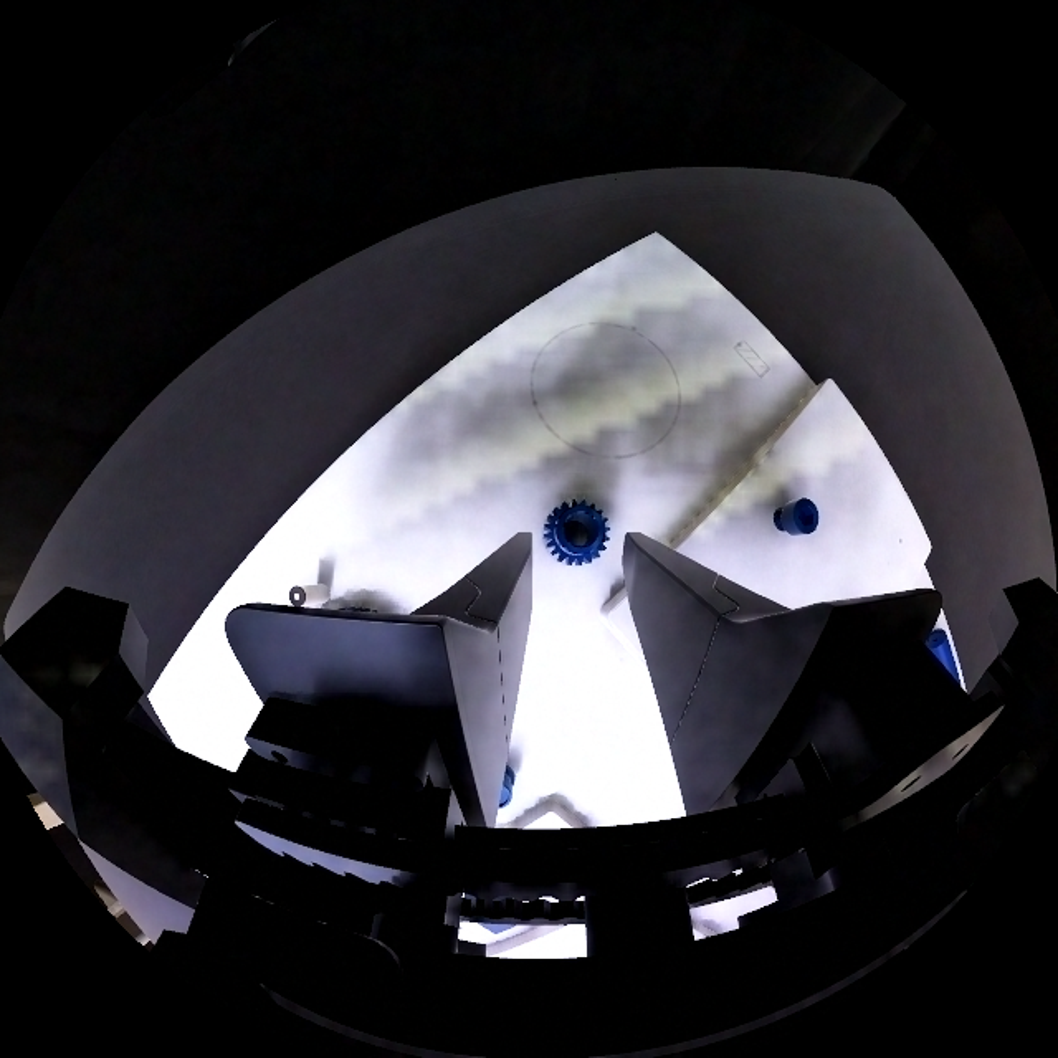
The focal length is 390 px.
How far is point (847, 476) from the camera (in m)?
0.13
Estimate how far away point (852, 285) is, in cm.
16.0
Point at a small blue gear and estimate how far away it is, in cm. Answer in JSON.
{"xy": [582, 513], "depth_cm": 12.2}
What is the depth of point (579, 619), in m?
0.14
